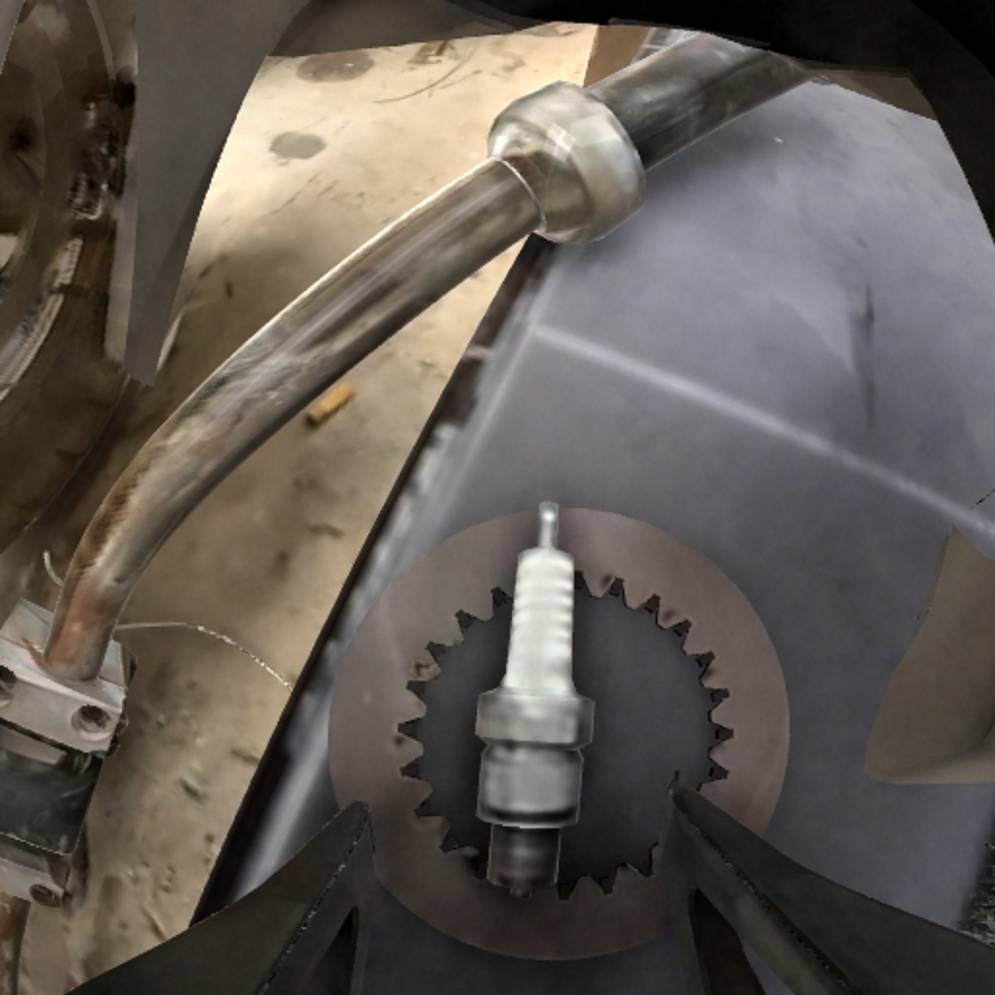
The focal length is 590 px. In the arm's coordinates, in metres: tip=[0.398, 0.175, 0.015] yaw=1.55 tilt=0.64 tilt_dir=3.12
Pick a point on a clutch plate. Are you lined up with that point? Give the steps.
Clutch plate: at (363, 701)
Going straight down, the gripper lands at: (517, 814)
Offset right in the image ≈ -0.030 m
Offset up in the image ≈ 0.022 m
Image right, in the arm's axes = (cos(yaw), sin(yaw)) = (cos(1.55), sin(1.55)) = (0.021, 1.000)
Image up, in the arm's axes = (-sin(yaw), cos(yaw)) = (-1.000, 0.021)
Move = offset right × image right + offset up × image up = -0.030 × (0.021, 1.000) + 0.022 × (-1.000, 0.021) = (-0.023, -0.030) m
Goal = tip + move = (0.398, 0.175) + (-0.023, -0.030) = (0.375, 0.145) m
Distance to move = √((-0.023)² + (-0.030)²) = 0.038 m
Lined up (within 0.02 m)? 0.038 ≥ 0.02, so no
